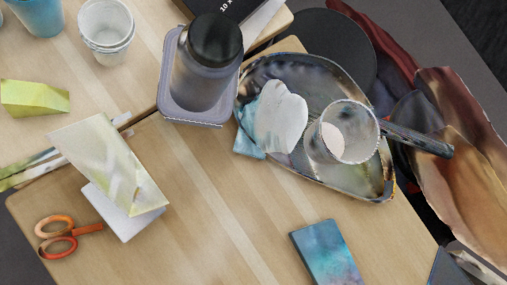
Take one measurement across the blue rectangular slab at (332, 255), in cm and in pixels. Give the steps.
Real size ≈ 8.5 cm
Edges: (306, 268), (348, 248)
Apparent size = √((348 - 306)² + (268 - 248)²) = 47 px
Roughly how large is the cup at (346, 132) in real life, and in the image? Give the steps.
Real size ≈ 13.2 cm
Edges: (305, 132), (380, 132)
Apparent size = 380 - 305 = 75 px
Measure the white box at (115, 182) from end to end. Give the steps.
Real size ≈ 13.6 cm
Edges: (73, 123), (139, 216)
Apparent size = √((139 - 73)² + (216 - 123)²) = 114 px
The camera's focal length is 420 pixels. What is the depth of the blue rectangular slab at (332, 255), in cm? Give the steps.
Depth = focal length × real size / apparent size = 420 × 8.5 / 47 = 76.0 cm
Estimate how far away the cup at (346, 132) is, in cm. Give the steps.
Depth = focal length × real size / apparent size = 420 × 13.2 / 75 = 73.9 cm
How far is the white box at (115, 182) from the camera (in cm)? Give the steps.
Depth = focal length × real size / apparent size = 420 × 13.6 / 114 = 50.1 cm
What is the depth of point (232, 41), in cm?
50.4
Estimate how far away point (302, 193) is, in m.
0.78
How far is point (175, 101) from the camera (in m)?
0.67
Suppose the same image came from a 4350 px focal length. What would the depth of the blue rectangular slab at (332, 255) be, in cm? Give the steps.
Depth = focal length × real size / apparent size = 4350 × 8.5 / 47 = 786.7 cm
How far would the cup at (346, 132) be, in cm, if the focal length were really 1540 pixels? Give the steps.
Depth = focal length × real size / apparent size = 1540 × 13.2 / 75 = 271.0 cm
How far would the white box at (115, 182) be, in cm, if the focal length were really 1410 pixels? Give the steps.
Depth = focal length × real size / apparent size = 1410 × 13.6 / 114 = 168.2 cm
